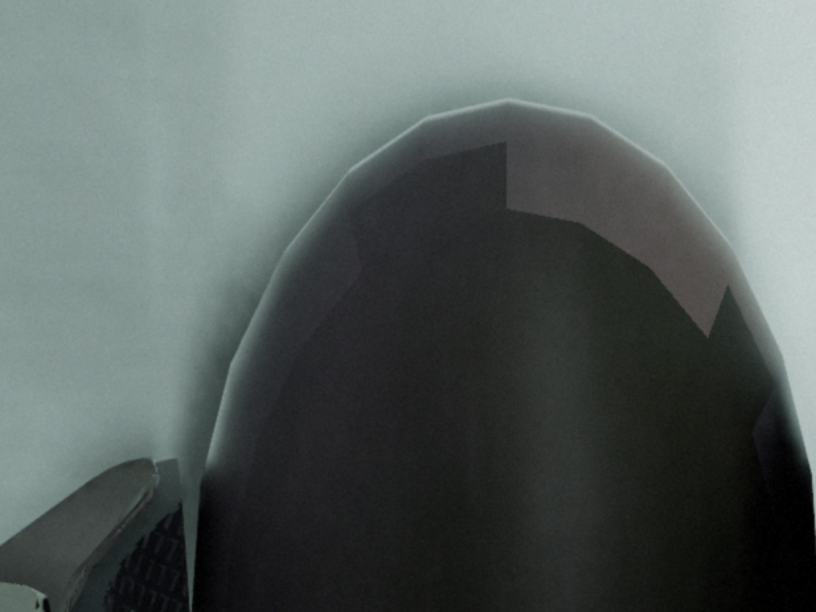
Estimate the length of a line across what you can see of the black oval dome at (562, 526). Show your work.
Real size ≈ 5.5 cm
Edges: (197, 526), (814, 526)
Size in pixels = 814 - 197 = 617 px
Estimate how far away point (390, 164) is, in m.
0.11
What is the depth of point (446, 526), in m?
0.10
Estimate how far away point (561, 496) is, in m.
0.10
